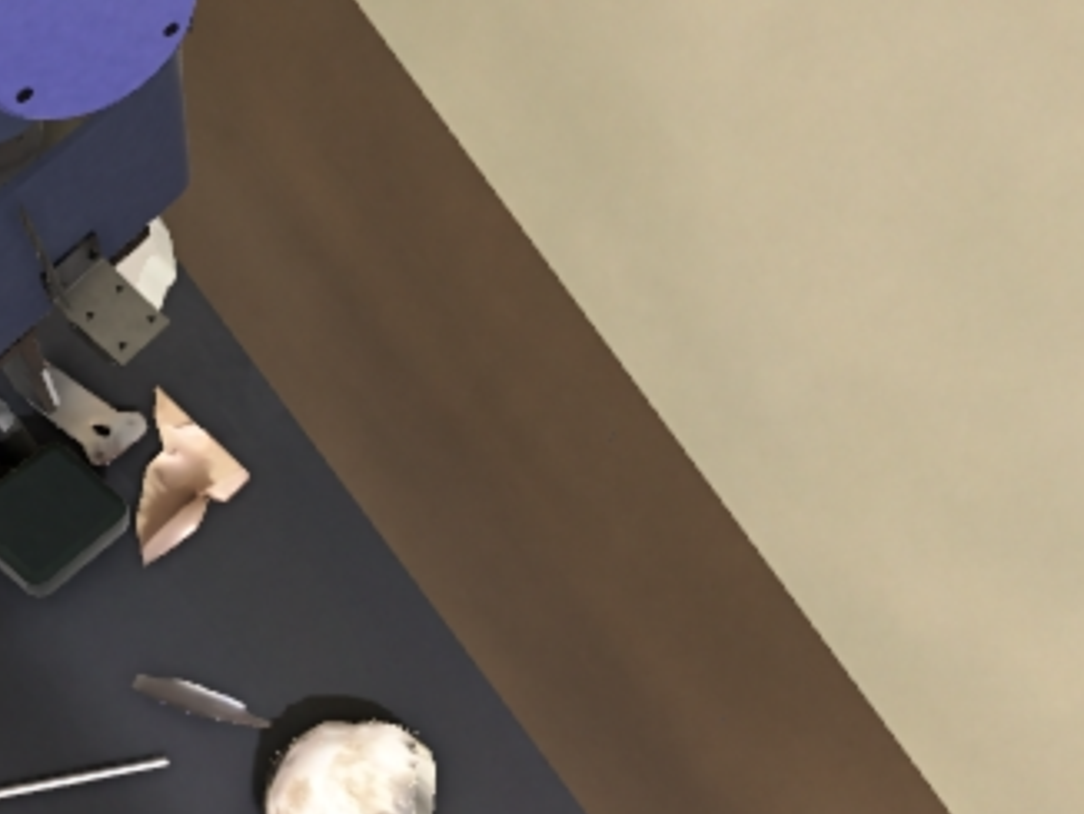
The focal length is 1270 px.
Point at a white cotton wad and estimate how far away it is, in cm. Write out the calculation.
Location: (327, 799)
Edges: (266, 790), (435, 790)
Span in the image = 435 - 266 = 169 px
True span ~ 7.9 cm
Depth = focal length * true span / span in the image = 1270 * 7.9 / 169 = 59.4 cm
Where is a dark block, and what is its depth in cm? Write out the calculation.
Location: (28, 526)
Edges: (8, 475), (84, 564)
Span in the image = sqrt((84 - 8)**2 + (564 - 475)**2) = 117 px
True span ~ 5.1 cm
Depth = focal length * true span / span in the image = 1270 * 5.1 / 117 = 55.4 cm
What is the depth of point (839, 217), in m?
0.413
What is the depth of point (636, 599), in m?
0.686
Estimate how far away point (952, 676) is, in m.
0.507
